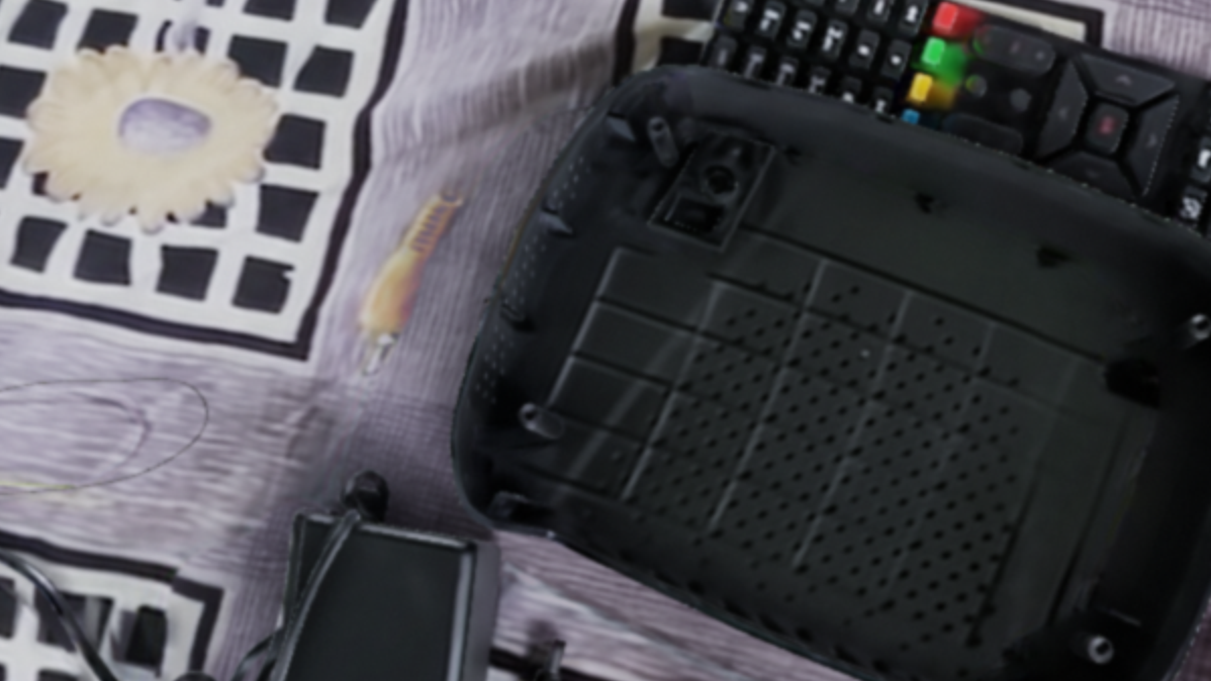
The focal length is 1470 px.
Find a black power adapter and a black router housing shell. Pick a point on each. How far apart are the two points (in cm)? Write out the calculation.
Black power adapter: at (399, 663), depth ≈ 34.4 cm
Black router housing shell: at (771, 431), depth ≈ 37.1 cm
Gap in the image plane ≈ 10.4 cm
Depth gap = 37.1 − 34.4 = 2.7 cm
Total distance = √(gap in the image plane² + depth gap²) = √(10.4² + 2.7²) = 10.7 cm
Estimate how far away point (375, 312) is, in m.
0.39
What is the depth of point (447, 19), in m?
0.40
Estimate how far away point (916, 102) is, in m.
0.38
